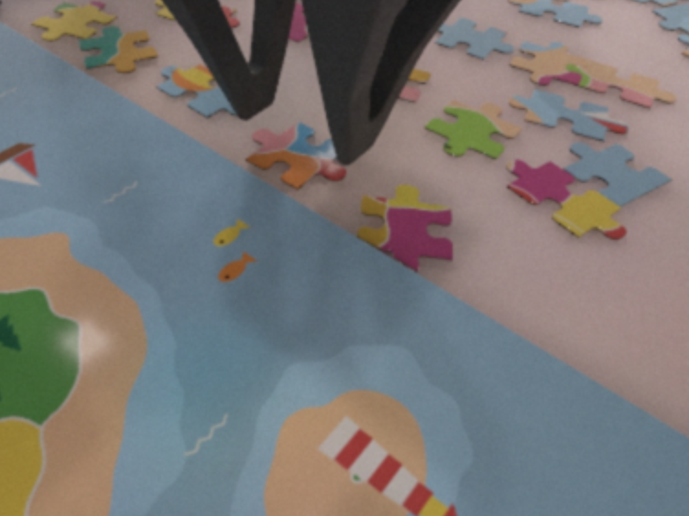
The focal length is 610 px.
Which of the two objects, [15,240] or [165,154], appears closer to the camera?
[15,240]

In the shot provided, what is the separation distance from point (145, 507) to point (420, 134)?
147 millimetres

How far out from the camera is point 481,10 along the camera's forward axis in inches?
11.08

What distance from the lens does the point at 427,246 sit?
0.577 feet

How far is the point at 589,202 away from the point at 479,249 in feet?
0.141

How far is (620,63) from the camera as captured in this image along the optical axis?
258mm

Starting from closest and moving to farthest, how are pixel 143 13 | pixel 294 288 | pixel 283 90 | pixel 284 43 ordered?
pixel 294 288
pixel 284 43
pixel 283 90
pixel 143 13

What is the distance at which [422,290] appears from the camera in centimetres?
16.2

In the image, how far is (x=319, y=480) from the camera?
0.126 meters

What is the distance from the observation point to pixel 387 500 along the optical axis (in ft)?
0.409

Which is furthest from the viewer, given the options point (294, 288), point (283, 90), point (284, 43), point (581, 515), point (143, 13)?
point (143, 13)

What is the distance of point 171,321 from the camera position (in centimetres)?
14.8

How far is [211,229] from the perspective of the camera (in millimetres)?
169

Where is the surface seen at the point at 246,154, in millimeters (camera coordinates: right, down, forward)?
(-32, -34, 199)

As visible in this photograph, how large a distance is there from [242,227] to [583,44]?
0.596 ft

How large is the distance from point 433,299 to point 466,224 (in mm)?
36

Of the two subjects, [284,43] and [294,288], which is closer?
[294,288]

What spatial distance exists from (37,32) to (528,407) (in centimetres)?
23.1

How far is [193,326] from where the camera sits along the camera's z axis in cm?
14.8

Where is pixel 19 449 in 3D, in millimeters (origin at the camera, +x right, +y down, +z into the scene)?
(-67, 39, 124)

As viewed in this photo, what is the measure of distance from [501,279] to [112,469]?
10.9cm

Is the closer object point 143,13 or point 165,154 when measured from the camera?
point 165,154

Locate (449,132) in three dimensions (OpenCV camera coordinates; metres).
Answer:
(0.036, -0.044, 0.213)
